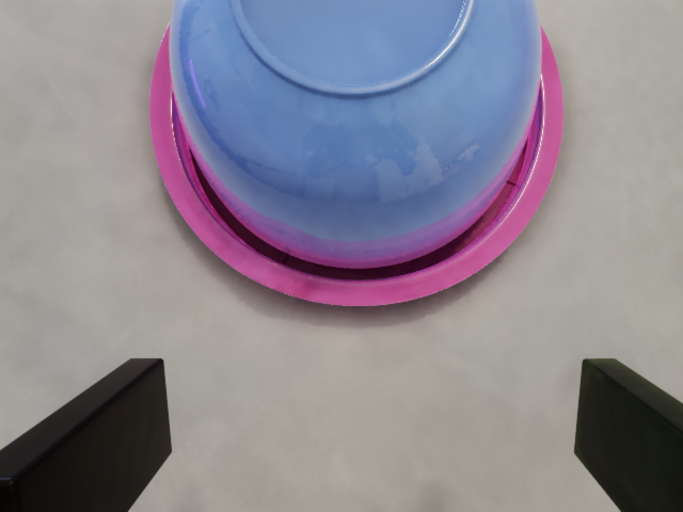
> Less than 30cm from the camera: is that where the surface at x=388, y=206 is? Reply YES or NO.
YES
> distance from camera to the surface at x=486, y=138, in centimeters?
Roughly 12.3cm.
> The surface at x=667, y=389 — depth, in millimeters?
Around 167mm.
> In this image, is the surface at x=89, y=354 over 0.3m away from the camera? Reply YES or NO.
NO
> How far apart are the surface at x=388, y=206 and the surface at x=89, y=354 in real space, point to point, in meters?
0.147m
